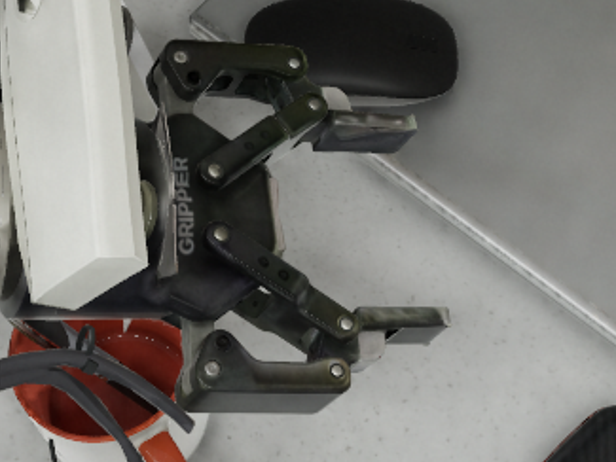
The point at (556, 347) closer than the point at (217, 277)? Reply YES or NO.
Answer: NO.
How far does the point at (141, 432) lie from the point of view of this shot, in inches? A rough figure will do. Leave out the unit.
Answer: 28
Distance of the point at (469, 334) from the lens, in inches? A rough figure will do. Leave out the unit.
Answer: 32
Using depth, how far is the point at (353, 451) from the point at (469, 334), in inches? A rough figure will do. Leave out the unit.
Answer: 3
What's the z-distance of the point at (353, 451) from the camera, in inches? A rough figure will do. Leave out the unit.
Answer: 32
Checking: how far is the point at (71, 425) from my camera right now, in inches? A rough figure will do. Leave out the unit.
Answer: 32
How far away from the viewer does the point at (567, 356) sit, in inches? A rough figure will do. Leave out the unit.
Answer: 32
